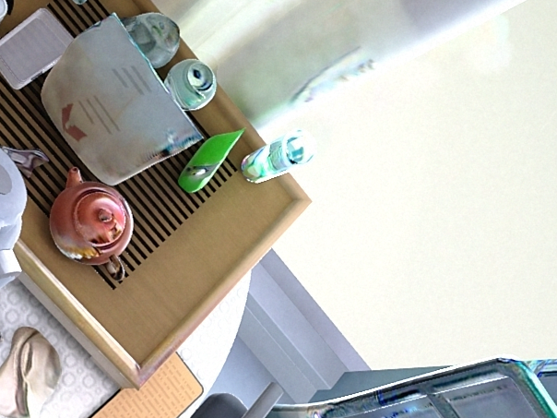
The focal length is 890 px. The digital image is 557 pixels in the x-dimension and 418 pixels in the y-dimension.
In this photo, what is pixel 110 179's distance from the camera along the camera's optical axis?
95.2 centimetres

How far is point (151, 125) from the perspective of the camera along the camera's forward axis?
2.817 feet

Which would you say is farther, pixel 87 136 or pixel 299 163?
pixel 299 163

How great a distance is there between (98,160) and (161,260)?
0.461 ft

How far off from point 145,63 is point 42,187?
0.21 m

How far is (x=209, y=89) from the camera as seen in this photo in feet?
3.28

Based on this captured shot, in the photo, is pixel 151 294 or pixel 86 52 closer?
pixel 86 52

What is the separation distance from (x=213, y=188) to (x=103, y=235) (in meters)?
0.18

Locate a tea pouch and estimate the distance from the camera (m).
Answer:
(98,80), 0.858 m

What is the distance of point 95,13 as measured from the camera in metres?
1.04

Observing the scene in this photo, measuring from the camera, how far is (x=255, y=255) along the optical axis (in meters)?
1.05

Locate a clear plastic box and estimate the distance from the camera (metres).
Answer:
(38, 55), 0.940 metres

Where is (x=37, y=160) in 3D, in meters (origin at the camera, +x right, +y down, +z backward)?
(-0.255, -0.051, -0.938)

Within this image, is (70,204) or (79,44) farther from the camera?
(70,204)

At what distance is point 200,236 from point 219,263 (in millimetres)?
39

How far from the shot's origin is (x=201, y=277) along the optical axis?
1.02 metres

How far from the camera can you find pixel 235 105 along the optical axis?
1.08m

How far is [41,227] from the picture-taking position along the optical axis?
93.2 cm

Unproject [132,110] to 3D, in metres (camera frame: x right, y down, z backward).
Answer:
(-0.141, -0.095, -0.861)
